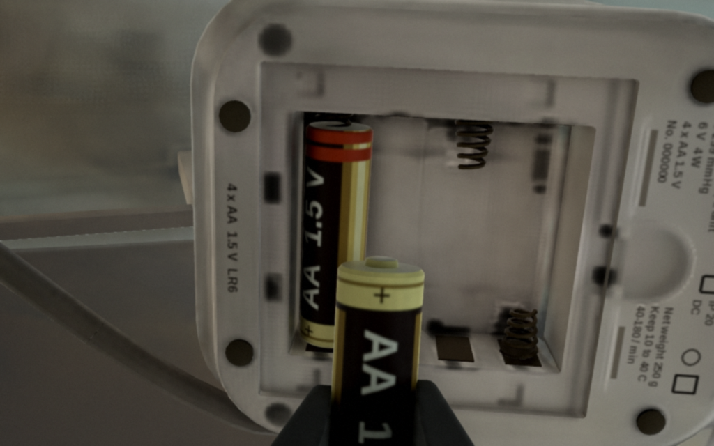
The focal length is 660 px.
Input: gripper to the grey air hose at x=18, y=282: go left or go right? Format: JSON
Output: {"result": "left"}
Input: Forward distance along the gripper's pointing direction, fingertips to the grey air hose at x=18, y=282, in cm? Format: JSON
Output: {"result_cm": 3.8}
